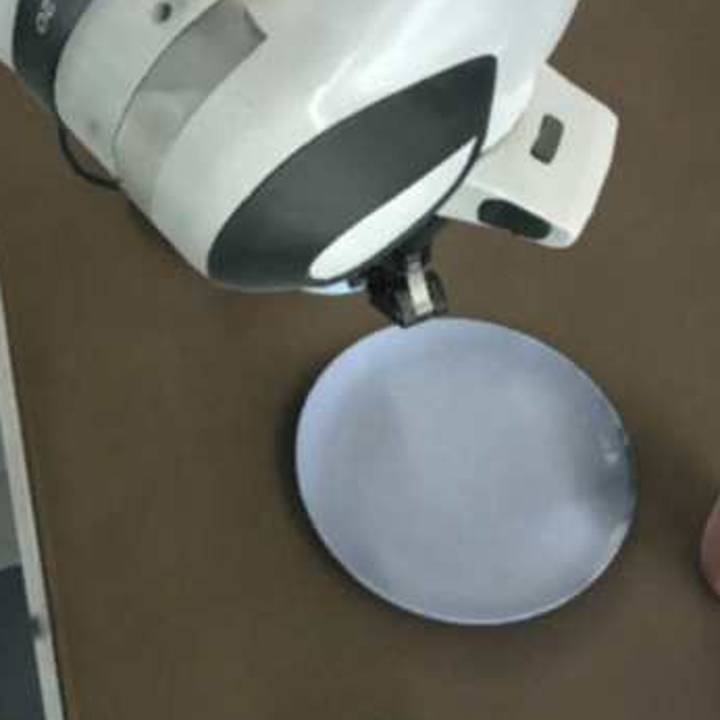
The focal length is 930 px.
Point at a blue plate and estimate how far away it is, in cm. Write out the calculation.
Location: (496, 465)
Opposite edges: (295, 471), (634, 471)
Apparent span = 634 - 295 = 339 px
Physical span ~ 22.4 cm
Distance from the camera = focal length * physical span / apparent span = 930 * 22.4 / 339 = 61.5 cm
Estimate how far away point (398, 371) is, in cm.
68.2
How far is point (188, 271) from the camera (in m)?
0.757
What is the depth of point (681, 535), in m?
0.613
